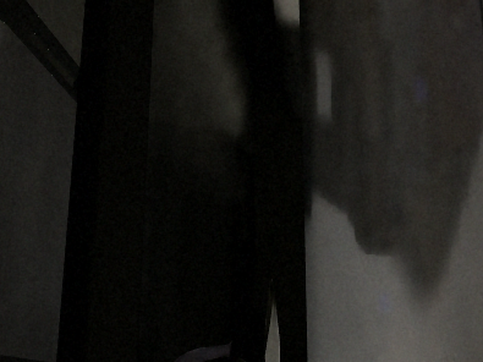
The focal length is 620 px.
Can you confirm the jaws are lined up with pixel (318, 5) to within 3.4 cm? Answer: No.
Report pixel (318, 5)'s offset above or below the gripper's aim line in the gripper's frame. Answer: Up: 6.9 cm.
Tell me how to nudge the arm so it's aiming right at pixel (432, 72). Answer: Left: 0.3 cm, then up: 5.3 cm.
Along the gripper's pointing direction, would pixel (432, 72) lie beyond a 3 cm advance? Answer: No.
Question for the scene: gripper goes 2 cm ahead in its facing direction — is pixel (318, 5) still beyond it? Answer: Yes.
